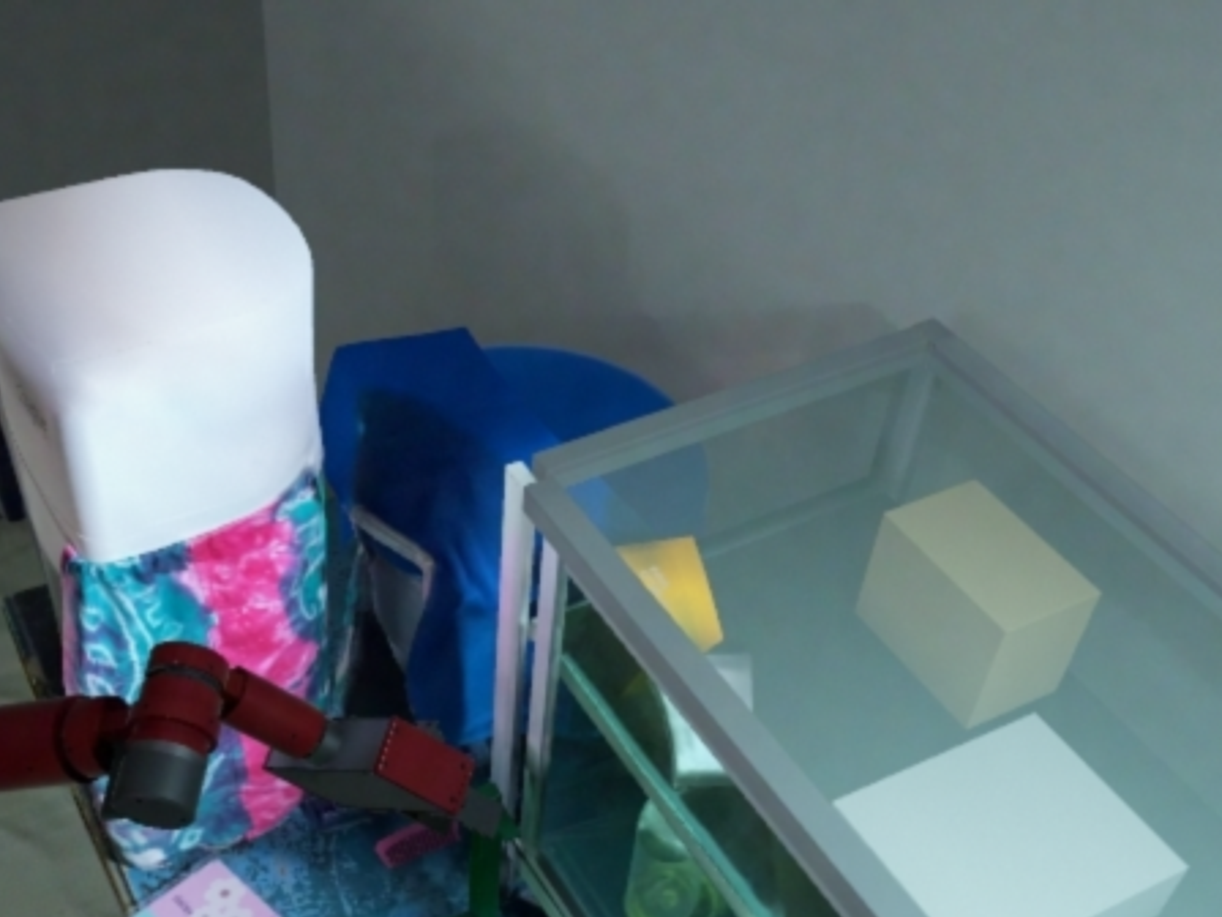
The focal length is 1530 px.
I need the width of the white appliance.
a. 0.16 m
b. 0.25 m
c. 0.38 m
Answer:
b.
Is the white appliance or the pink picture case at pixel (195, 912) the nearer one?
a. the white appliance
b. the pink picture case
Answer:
a.
